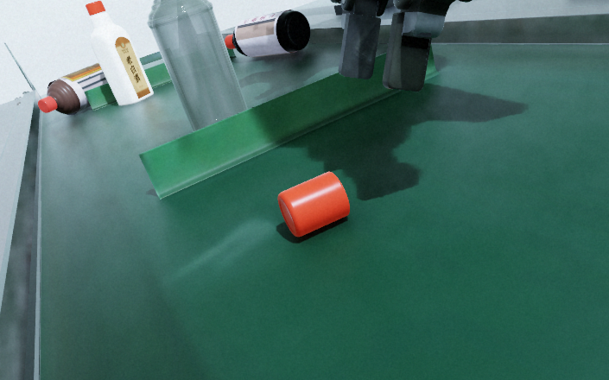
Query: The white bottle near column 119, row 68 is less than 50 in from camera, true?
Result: Yes
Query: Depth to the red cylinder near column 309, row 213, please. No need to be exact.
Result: 11 in
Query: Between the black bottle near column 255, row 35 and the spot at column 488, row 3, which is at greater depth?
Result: The black bottle near column 255, row 35
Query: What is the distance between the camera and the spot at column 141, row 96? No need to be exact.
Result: 35 in
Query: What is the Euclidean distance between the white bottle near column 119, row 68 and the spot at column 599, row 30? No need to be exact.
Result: 29 in
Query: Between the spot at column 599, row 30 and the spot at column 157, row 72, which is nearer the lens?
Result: The spot at column 599, row 30
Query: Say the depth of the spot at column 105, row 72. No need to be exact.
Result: 35 in
